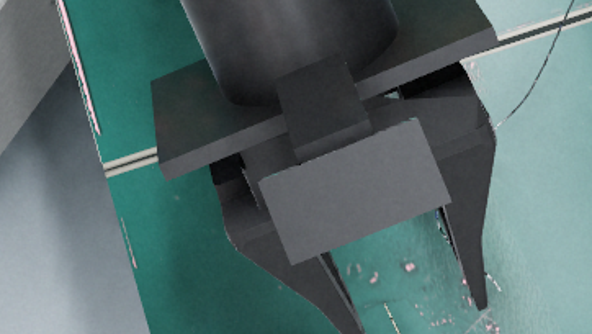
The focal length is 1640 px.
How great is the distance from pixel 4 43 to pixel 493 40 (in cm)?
77.1

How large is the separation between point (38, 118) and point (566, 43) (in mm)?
847

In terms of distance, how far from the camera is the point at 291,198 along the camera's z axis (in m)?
0.403

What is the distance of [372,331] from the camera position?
0.583 meters

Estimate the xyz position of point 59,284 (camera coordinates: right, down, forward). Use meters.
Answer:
(-0.196, 0.097, 1.354)

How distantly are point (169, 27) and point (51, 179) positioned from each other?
2.554 ft

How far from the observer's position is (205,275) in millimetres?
592

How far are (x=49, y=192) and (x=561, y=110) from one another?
835 millimetres

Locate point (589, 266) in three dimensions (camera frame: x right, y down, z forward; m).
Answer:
(0.102, 0.034, 0.580)

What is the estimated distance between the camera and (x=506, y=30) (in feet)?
1.964

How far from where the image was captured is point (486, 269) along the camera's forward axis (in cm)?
58.4

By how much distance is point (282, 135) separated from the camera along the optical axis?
0.468m

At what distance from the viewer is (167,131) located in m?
0.485

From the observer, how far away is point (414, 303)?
0.584 meters

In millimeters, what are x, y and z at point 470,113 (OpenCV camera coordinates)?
(50, -15, 472)

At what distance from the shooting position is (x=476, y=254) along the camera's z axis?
20.06 inches

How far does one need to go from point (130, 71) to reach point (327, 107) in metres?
0.203
